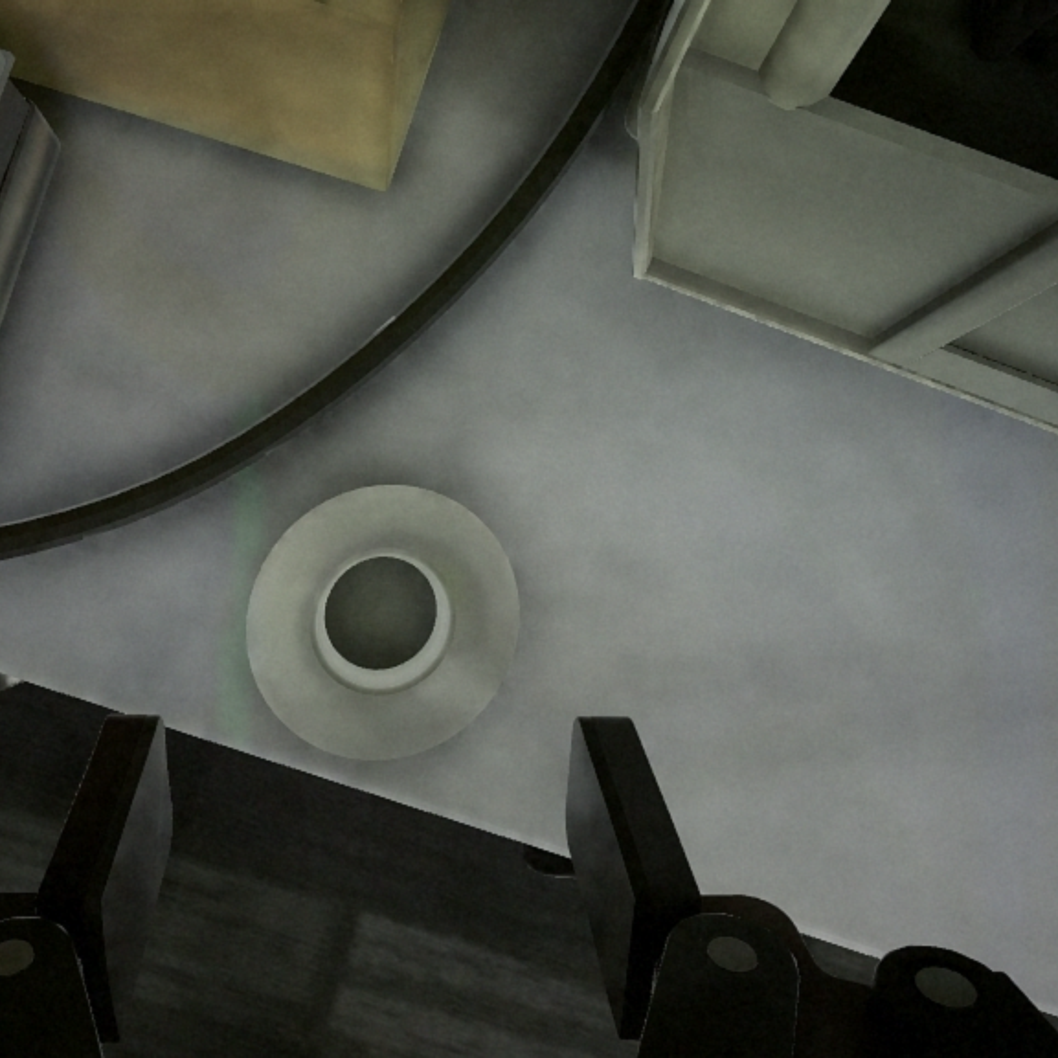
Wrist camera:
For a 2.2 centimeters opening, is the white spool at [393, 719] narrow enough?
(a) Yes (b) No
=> (b)
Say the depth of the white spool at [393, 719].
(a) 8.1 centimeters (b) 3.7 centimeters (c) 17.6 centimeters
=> (c)
